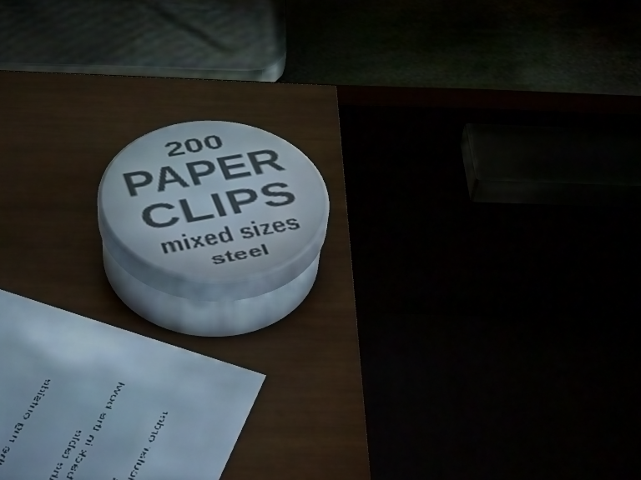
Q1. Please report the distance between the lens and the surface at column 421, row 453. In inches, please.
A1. That's 31.0 in.

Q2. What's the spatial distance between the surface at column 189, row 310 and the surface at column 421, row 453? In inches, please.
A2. roughly 9.9 in

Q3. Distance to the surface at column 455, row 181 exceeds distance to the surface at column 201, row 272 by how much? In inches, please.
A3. The gap is 8.0 in.

